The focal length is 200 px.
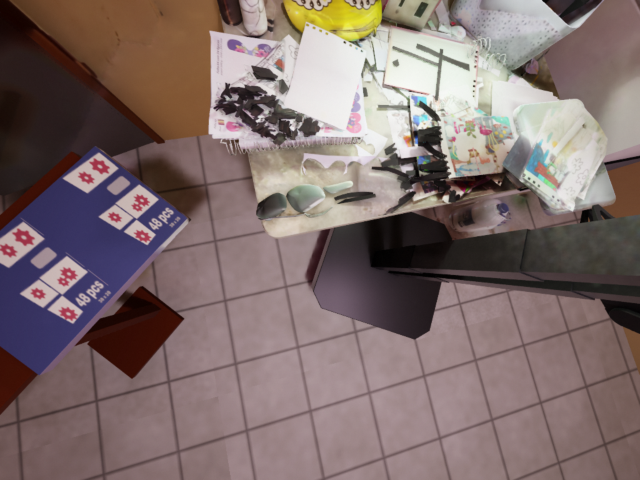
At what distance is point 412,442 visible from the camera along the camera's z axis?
1.14 metres

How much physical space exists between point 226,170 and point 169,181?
330 millimetres

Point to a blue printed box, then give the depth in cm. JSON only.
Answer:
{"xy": [129, 224], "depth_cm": 46.2}

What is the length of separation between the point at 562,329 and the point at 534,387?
0.42 metres

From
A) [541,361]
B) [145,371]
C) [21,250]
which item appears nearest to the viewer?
[21,250]

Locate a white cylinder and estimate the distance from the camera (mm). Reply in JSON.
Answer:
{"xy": [254, 22], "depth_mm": 418}

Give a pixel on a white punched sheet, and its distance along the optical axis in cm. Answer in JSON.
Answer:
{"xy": [325, 80], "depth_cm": 40.9}

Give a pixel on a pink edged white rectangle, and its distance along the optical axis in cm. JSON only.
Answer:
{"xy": [401, 77], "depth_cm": 45.8}

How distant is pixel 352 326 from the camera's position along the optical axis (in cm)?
117.8

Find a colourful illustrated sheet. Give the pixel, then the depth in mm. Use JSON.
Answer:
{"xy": [475, 147], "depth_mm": 443}

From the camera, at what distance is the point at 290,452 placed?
1070 millimetres

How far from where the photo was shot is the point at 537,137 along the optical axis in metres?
0.45

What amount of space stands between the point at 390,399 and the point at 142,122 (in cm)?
201.7

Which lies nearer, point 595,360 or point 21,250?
point 21,250

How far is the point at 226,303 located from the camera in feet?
3.69

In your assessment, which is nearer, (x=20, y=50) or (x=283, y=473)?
(x=20, y=50)

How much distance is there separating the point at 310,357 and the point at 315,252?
597 millimetres

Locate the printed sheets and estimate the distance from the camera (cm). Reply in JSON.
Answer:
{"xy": [235, 48], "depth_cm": 40.6}

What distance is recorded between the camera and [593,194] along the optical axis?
45.2 centimetres

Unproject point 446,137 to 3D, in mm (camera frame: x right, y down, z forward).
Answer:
(276, -224, 436)

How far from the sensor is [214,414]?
105.6cm

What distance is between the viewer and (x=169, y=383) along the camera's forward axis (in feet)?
3.46

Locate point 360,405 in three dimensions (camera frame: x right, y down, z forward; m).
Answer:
(0.232, 0.939, 1.131)
